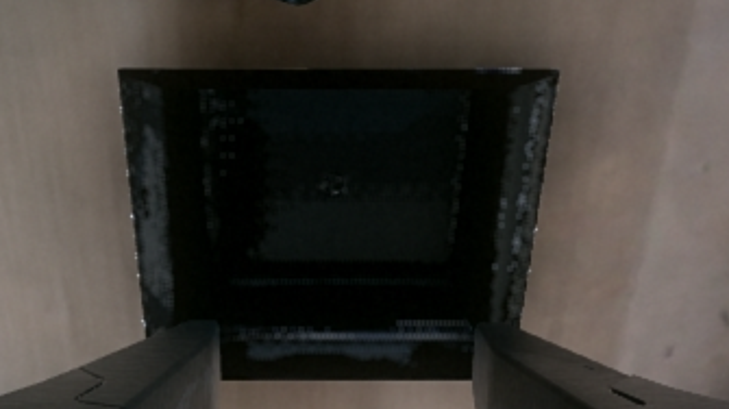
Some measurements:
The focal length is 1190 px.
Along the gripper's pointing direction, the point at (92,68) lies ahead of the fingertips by 35 millimetres.
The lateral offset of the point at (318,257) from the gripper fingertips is 3 millimetres left.
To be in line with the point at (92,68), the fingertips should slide 38 millimetres left.
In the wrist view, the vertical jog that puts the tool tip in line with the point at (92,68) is 29 millimetres up.
